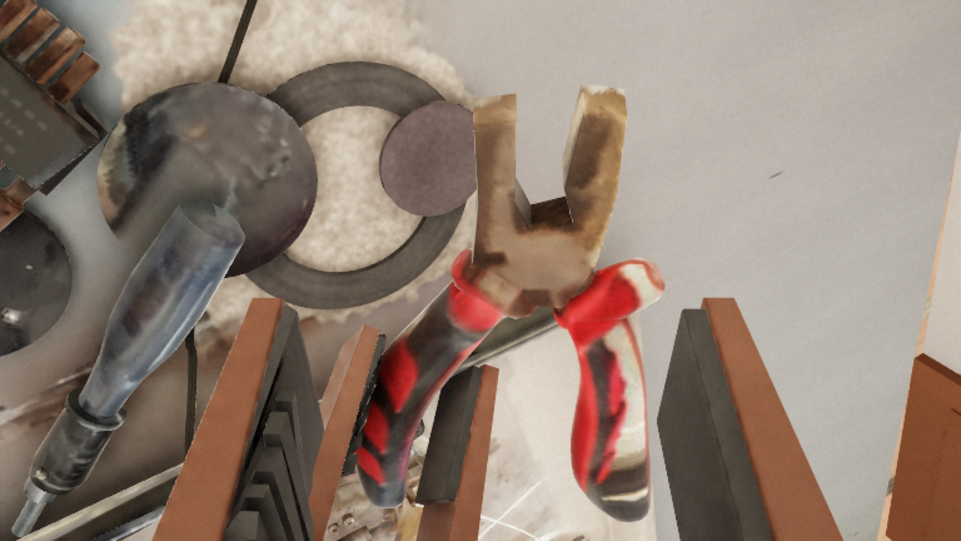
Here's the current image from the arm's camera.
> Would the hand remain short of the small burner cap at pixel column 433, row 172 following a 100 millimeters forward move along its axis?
yes
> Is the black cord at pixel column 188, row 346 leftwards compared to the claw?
yes
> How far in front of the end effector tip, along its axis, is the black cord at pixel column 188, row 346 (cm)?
About 17.1 centimeters, forward only.
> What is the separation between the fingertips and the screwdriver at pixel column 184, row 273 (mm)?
242 millimeters, roughly.
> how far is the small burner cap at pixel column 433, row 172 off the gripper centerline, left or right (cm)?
I'd say 2.4 centimeters left.
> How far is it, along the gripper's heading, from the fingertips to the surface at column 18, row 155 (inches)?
It's 6.6 inches.
